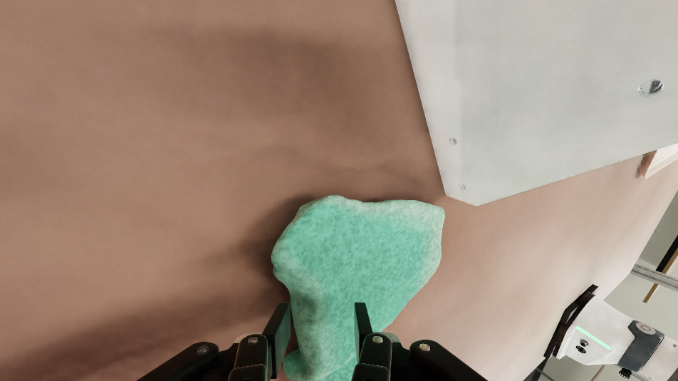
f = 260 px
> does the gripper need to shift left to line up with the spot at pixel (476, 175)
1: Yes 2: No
2
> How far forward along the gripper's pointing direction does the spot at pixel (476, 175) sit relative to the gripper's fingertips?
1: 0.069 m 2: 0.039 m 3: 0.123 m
2
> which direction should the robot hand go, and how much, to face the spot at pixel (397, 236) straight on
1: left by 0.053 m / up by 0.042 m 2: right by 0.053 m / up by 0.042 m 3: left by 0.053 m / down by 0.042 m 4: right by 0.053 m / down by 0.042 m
2
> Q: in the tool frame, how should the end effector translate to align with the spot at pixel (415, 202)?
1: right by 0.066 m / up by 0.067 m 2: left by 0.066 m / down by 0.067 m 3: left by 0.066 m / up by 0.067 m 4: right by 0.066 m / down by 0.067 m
1
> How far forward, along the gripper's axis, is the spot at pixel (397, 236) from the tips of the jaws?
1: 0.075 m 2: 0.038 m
2
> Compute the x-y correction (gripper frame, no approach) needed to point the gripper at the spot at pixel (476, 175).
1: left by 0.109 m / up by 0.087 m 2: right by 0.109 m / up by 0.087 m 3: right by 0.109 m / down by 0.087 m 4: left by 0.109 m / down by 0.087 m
2
